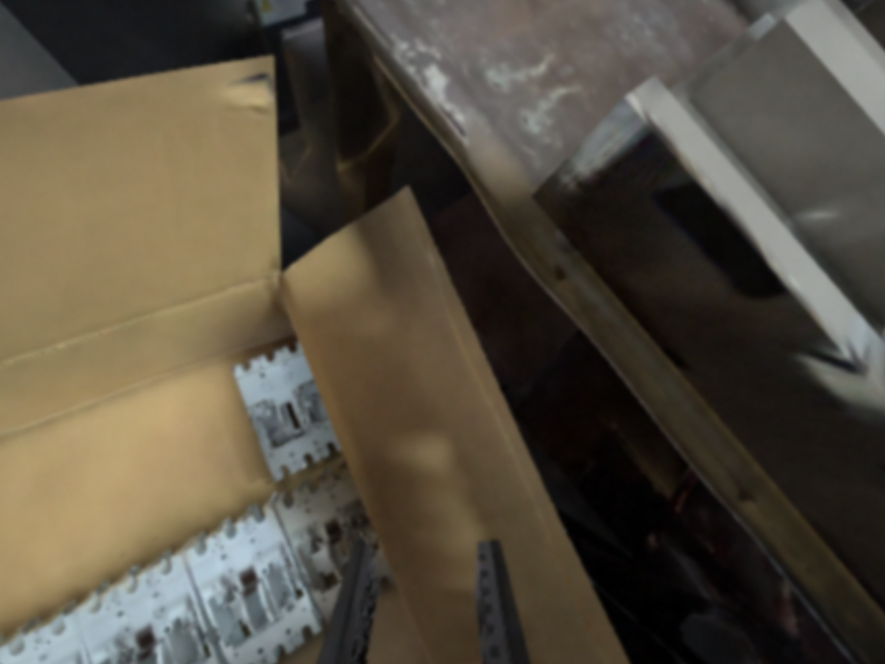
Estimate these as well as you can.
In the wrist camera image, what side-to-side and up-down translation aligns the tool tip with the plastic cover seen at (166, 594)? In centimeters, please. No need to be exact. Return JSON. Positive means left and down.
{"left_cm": 23, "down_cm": 21}
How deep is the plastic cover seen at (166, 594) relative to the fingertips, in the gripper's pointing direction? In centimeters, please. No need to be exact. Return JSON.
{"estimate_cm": 11}
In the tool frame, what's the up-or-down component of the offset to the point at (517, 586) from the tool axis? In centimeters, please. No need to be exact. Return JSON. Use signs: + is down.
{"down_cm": 9}
